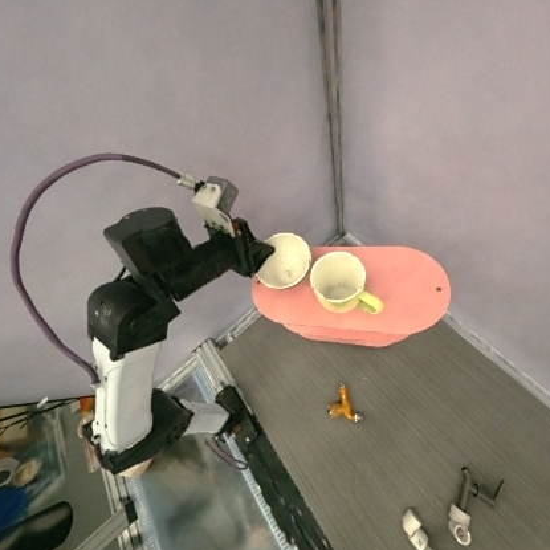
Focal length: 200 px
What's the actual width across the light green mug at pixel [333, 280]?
The light green mug at pixel [333, 280]: about 78 mm.
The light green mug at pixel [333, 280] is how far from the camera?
It's roughly 402 mm from the lens.
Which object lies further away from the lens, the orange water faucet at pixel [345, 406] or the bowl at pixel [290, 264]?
The orange water faucet, I'd say.
